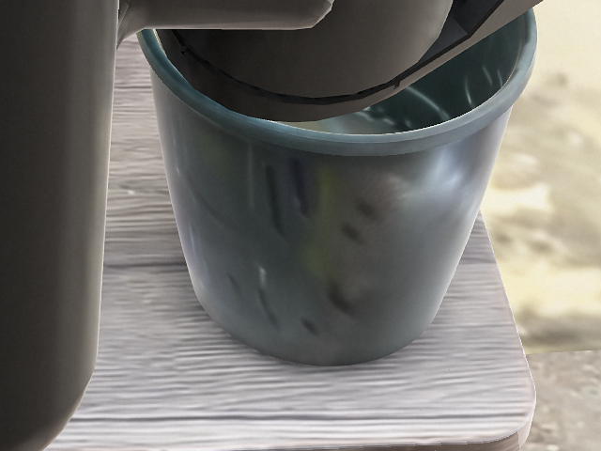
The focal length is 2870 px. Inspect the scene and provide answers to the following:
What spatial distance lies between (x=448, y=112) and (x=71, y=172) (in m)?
0.596

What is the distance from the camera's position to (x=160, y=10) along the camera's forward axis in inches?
29.40

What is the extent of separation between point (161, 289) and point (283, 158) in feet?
0.535

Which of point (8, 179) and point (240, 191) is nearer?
point (8, 179)

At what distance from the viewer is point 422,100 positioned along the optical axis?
51.30 inches

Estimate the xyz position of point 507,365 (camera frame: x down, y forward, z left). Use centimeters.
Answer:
(6.3, 129.1, -9.3)

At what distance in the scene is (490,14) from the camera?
821 mm

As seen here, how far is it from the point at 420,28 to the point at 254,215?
408 mm

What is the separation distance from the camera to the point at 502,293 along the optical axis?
1.325m

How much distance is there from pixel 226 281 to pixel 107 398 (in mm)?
73

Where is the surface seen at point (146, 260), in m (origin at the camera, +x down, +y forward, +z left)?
(0.016, 1.316, 0.071)

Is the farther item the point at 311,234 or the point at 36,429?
the point at 311,234

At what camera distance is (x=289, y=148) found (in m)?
1.155

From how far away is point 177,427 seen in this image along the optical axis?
1241 millimetres

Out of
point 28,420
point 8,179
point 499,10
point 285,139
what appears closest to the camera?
point 8,179

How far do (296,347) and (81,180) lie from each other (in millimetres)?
552

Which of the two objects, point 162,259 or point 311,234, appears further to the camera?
point 162,259

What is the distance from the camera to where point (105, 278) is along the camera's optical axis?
1304 mm

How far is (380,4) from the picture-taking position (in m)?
0.767

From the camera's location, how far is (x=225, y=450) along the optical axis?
1235 millimetres

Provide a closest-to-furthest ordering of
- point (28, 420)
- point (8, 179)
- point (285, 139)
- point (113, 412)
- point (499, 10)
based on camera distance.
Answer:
1. point (8, 179)
2. point (28, 420)
3. point (499, 10)
4. point (285, 139)
5. point (113, 412)

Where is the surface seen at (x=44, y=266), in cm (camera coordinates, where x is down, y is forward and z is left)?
(1.0, 72.1, 6.4)

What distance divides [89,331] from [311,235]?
1.444 feet
